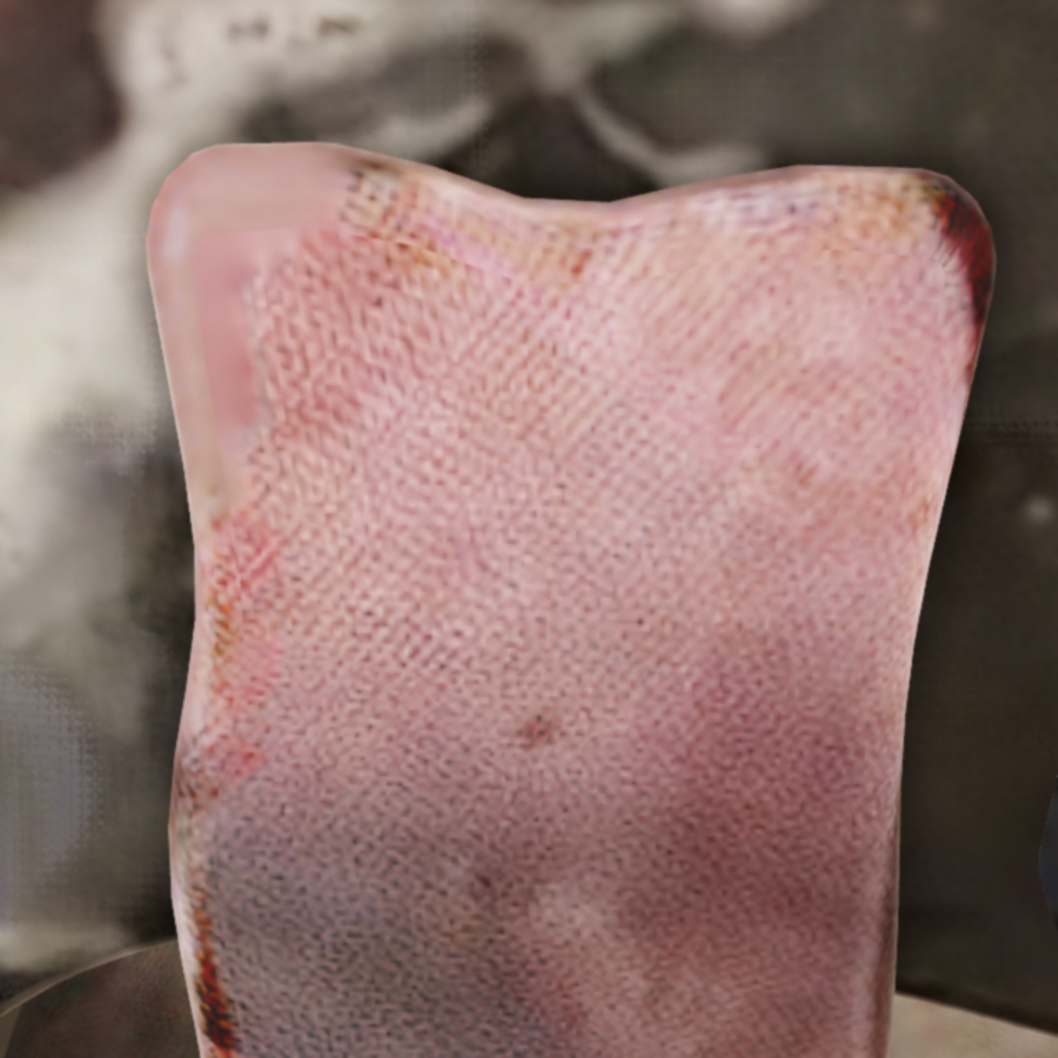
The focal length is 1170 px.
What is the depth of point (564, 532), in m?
0.10
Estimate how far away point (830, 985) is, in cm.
11.1
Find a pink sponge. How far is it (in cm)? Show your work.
Position in the image: (569, 737)
Edges: (195, 599), (922, 599)
Size in pixels = 922 − 195 = 727 px
True size ≈ 6.3 cm
Distance = focal length × true size ÷ size in pixels = 1170 × 6.3 ÷ 727 = 10.1 cm
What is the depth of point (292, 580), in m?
0.10
